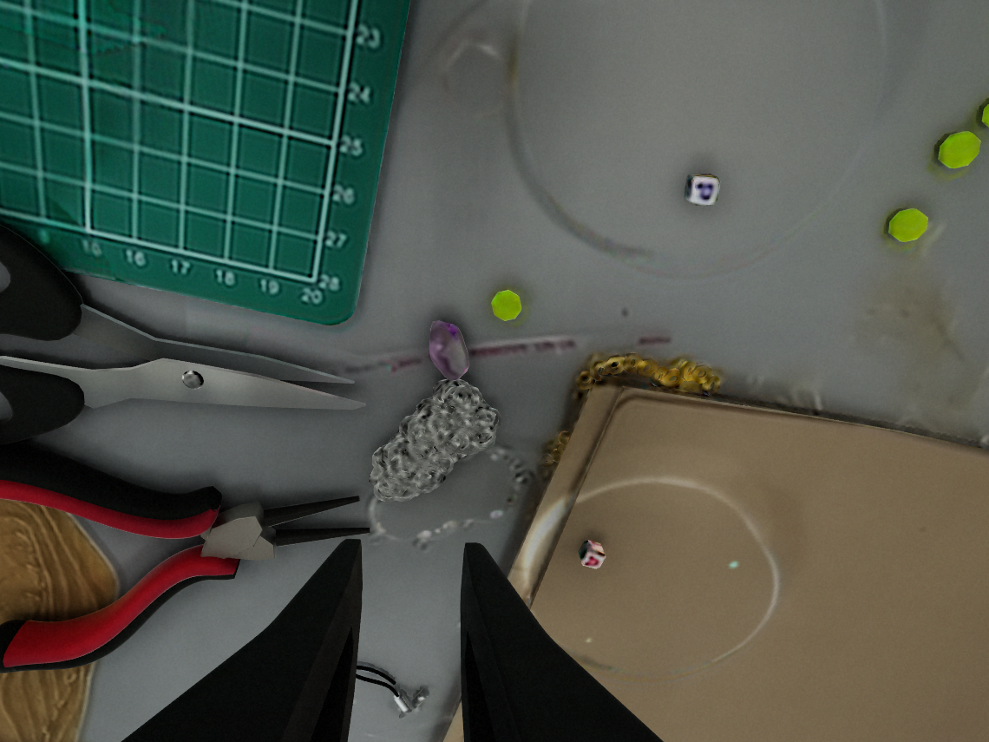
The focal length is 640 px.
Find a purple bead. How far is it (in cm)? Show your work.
Position in the image: (442, 343)
Endpoints: (442, 322), (454, 380)
Span in the image = sqrt((454 - 442)^2 + (380 - 322)^2) = 59 px
Real span ≈ 1.5 cm
Distance from the camera = focal length * real span / span in the image = 640 * 1.5 / 59 = 16.3 cm
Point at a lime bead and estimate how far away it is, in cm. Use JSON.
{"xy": [961, 142], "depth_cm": 13.1}
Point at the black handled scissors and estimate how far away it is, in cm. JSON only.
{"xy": [50, 303], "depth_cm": 14.3}
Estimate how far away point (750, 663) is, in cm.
20.7
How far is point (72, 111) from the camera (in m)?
0.130
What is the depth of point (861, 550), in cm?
18.4
